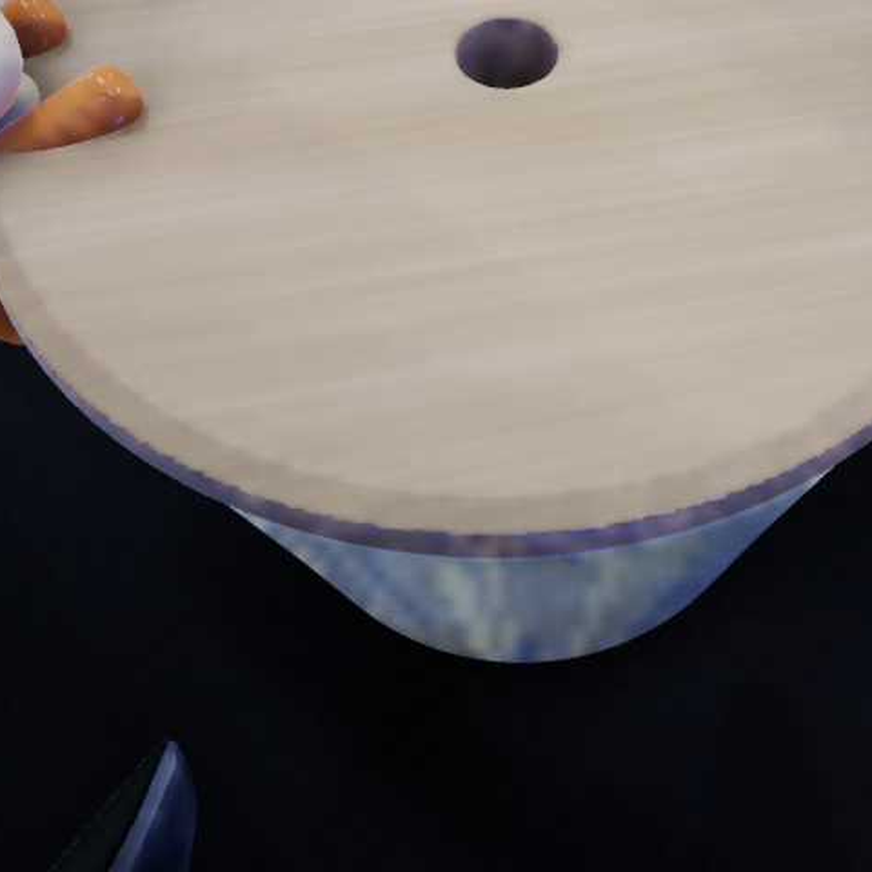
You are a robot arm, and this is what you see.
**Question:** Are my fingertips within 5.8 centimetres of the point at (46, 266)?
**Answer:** No.

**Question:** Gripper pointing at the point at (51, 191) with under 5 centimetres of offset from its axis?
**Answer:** No.

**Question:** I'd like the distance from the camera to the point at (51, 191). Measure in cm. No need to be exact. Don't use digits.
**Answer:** Eight centimetres.

